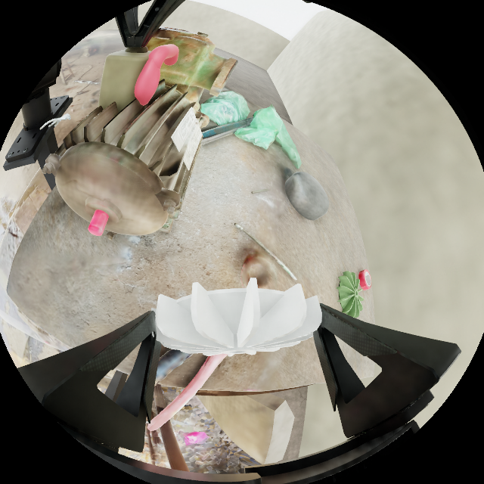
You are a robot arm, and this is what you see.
Up or down relative to the camera picture to get the arm pointing at the green plastic bag at (269, 131)?
Up.
Up or down relative to the camera picture to get the arm pointing at the electric motor at (110, 162)?
Up.
Robot, how far are your fingertips from the green impeller at (349, 290)?
Approx. 32.8 cm.
